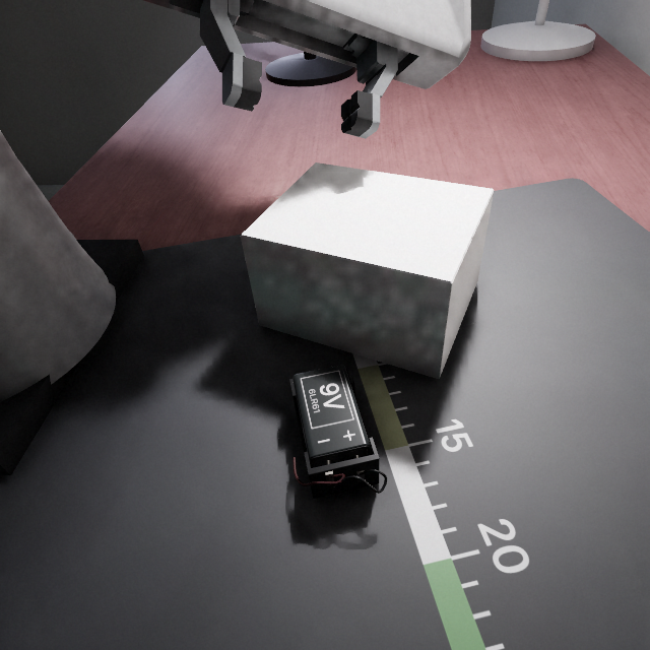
**Question:** Q: distance between the desk lamp at [507, 38] and the white box at [368, 263]? Reply in plain English.
**Answer:** Looks like 568 mm.

**Question:** The desk lamp at [507, 38] — depth? Reply in plain English.
**Answer:** 613 mm, roughly.

**Question:** What is the direct line distance between the spot at pixel [536, 305] and the spot at pixel [433, 44]? Reply in plain English.
**Answer:** Somewhere around 158 mm.

**Question:** Does the gap between the lens and the small black battery pack at [331, 441] exceed 100 mm? True or false?
**Answer:** True.

